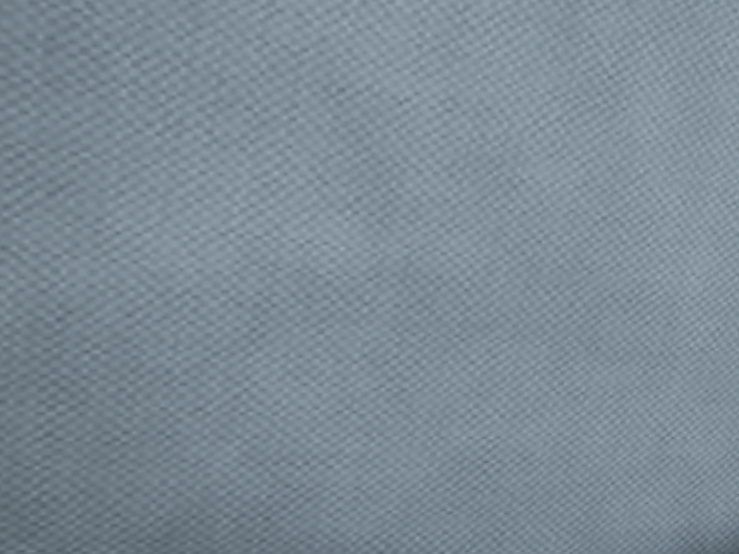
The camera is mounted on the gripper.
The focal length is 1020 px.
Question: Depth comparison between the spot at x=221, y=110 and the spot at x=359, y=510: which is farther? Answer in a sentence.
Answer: The more distant is the spot at x=359, y=510.

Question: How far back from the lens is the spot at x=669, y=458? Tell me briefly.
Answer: Close to 184 mm.

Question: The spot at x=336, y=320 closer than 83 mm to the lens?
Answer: No.

